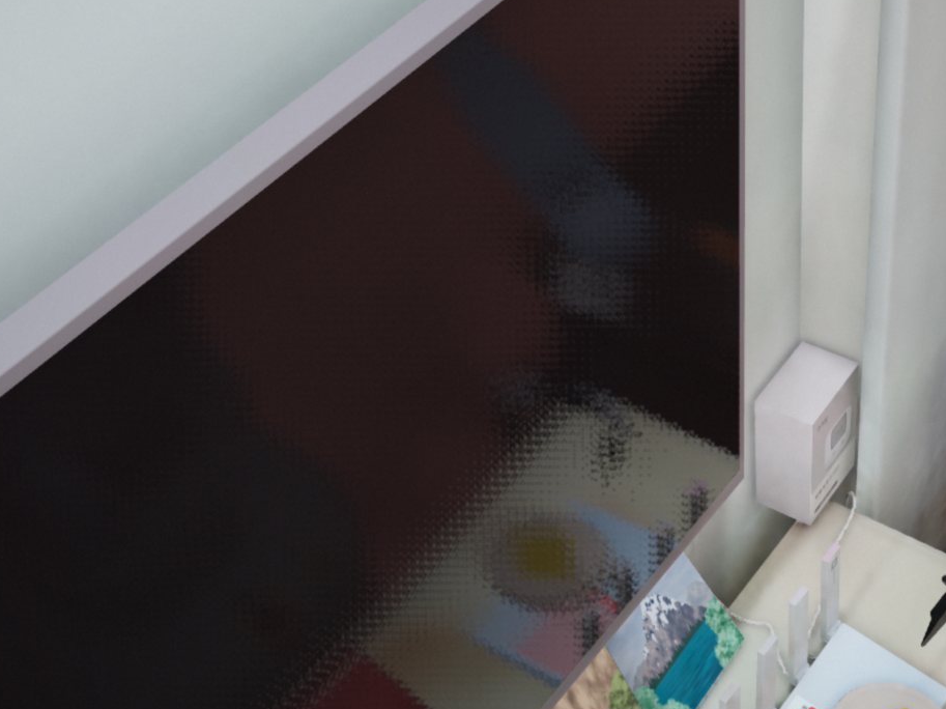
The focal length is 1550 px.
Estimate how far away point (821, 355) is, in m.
1.776
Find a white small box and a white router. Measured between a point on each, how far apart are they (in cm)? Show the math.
White small box: pixel (811, 457), depth ≈ 173.9 cm
White router: pixel (826, 683), depth ≈ 163.5 cm
Offset in the image plane ≈ 22.9 cm
Depth offset = 173.9 − 163.5 = 10.4 cm
Straight-line distance = √(offset in the image plane² + depth offset²) = √(22.9² + 10.4²) = 25.2 cm
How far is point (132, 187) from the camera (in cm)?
87.5
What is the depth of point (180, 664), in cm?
89.5
